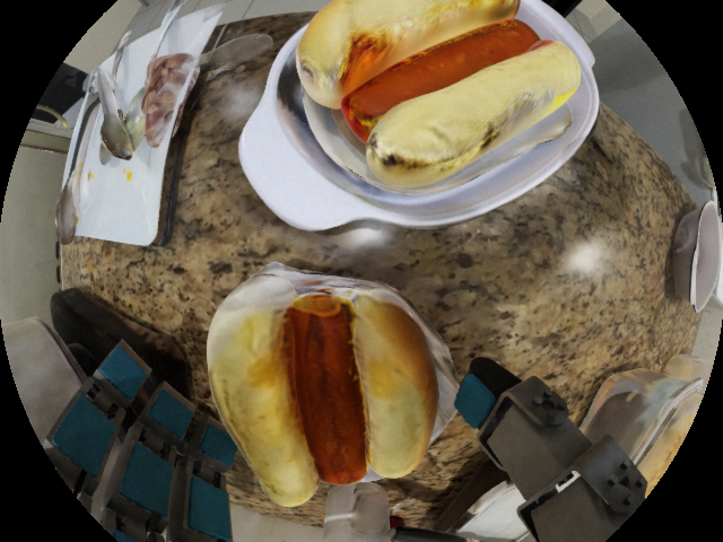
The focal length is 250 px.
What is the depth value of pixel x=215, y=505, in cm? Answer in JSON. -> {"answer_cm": 7}
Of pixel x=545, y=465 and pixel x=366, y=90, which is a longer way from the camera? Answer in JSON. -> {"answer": "pixel x=366, y=90"}
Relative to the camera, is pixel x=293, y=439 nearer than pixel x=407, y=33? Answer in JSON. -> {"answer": false}
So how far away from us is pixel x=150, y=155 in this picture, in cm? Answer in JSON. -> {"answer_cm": 14}
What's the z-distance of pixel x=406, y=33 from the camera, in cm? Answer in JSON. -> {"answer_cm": 7}
